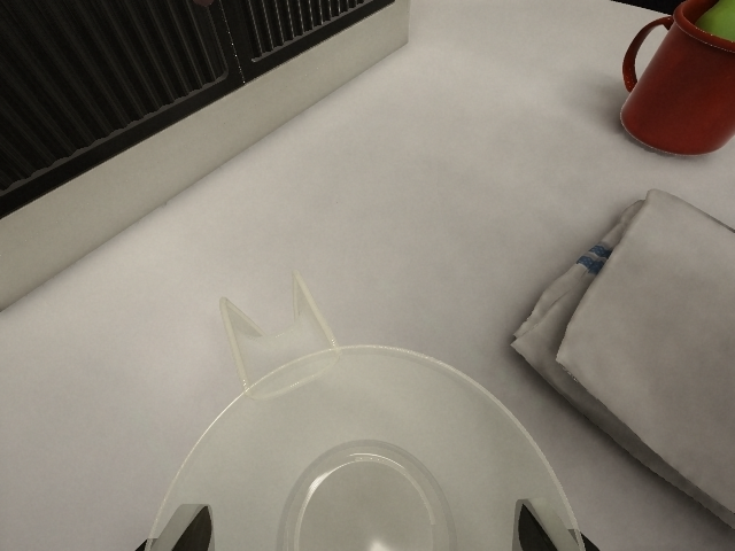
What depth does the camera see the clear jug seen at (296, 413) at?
106 millimeters
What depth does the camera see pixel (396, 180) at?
271 millimeters
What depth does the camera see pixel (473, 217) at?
248 millimeters
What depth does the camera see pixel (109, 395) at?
180 millimeters
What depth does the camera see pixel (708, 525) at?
148 millimeters
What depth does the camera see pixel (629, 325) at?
173 millimeters
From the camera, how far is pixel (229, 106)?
261 millimeters
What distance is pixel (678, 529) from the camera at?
147 millimeters
